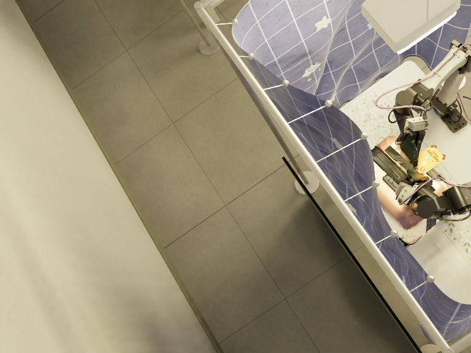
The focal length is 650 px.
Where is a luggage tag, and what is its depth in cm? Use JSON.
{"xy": [428, 155], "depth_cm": 218.5}
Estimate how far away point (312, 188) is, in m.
3.432
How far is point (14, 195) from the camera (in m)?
2.205
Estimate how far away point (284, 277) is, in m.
3.355
